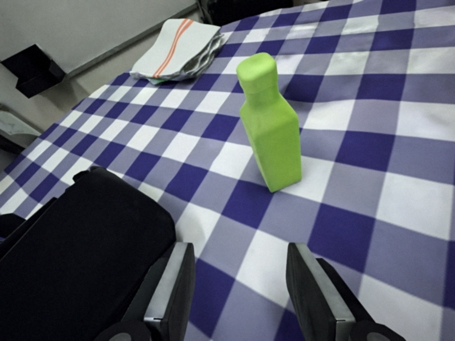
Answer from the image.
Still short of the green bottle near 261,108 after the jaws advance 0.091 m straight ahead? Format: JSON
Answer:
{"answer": false}
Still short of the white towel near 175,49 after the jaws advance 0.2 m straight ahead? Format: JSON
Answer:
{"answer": true}
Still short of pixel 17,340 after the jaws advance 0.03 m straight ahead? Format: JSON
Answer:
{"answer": false}
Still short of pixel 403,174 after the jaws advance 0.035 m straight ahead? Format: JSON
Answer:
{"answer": true}
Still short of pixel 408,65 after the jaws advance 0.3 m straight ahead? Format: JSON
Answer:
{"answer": false}
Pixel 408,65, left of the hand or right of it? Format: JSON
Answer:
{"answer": "right"}
